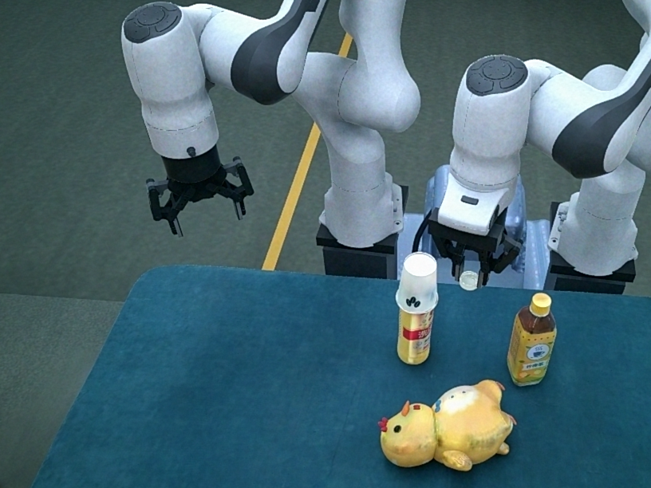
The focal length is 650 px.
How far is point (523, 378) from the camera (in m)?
1.137
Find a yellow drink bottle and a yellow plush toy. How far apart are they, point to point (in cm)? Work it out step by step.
Yellow drink bottle: pixel (522, 358), depth ≈ 109.8 cm
Yellow plush toy: pixel (462, 426), depth ≈ 99.0 cm
Gap in the image plane ≈ 13.9 cm
Depth gap = 109.8 - 99.0 = 10.8 cm
Distance = √(gap in the image plane² + depth gap²) = √(13.9² + 10.8²) = 17.6 cm
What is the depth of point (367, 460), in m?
1.064
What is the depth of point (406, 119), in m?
1.146
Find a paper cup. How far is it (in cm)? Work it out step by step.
Pixel: (421, 279)
Opposite edges: (416, 252), (416, 313)
Apparent size = 313 - 252 = 61 px
Actual size ≈ 10.2 cm
Distance from the camera = focal length · actual size / apparent size = 650 · 10.2 / 61 = 108.7 cm
